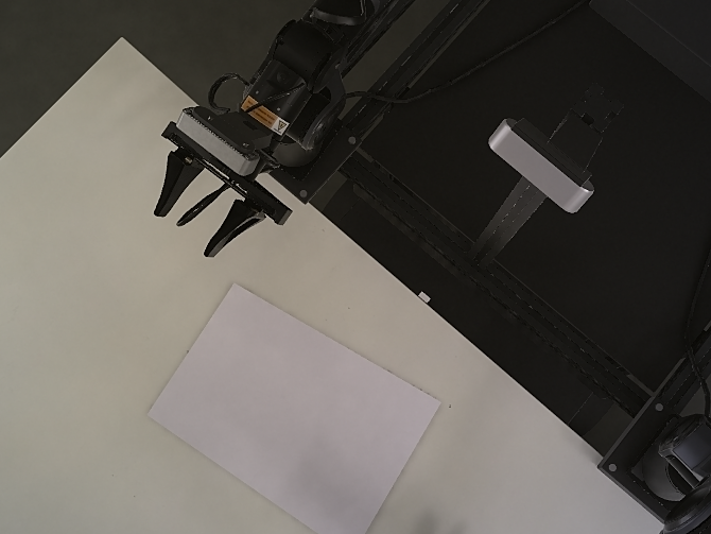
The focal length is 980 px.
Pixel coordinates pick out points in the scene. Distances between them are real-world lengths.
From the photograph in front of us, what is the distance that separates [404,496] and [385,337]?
0.634 feet

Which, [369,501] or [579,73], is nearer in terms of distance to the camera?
[369,501]

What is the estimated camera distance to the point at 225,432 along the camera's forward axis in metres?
1.179

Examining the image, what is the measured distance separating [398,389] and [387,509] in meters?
0.143

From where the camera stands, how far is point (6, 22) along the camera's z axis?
207.0cm

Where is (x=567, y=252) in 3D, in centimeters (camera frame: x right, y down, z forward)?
(27.4, -1.9, 126.8)

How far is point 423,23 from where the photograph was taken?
2111 mm

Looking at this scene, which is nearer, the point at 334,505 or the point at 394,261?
the point at 334,505

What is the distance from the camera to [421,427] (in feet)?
3.904

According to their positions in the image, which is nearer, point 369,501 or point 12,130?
point 369,501

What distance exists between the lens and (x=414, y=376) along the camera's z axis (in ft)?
3.952

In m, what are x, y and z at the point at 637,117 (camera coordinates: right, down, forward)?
(0.377, -0.200, 1.310)

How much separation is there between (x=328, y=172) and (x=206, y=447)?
0.371 m

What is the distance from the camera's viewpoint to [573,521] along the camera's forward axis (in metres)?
1.177

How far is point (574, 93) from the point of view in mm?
1313

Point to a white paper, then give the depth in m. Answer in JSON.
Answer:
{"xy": [274, 428], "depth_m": 1.182}

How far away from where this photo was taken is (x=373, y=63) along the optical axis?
6.848 ft

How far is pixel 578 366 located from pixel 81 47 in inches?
52.12
